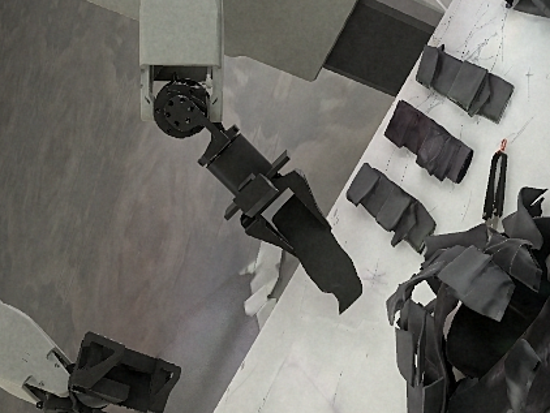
Q: What's the spatial distance between the point at 381,95 and the dark fabric scraps at 518,245?
A) 221 cm
B) 874 cm
C) 111 cm
D) 439 cm
A: A)
Q: What's the front-to-back distance from the point at 24,321 to the point at 381,95, relative to the camera?
A) 163 cm
B) 340 cm
A: A)
Q: What's the depth of the dark fabric scraps at 518,245 in this frame?
A) 181 cm
B) 103 cm
A: B)
Q: Is it the case that the point at 389,103 is closer to the camera than the point at 59,384?
A) No
B) Yes
A: A)
Q: dist the point at 59,384 to the point at 80,386?
A) 22 cm
B) 12 cm
C) 4 cm
D) 7 cm
A: B)
Q: Depth estimate for the point at 437,89, please.
A) 256 cm
B) 139 cm
A: B)
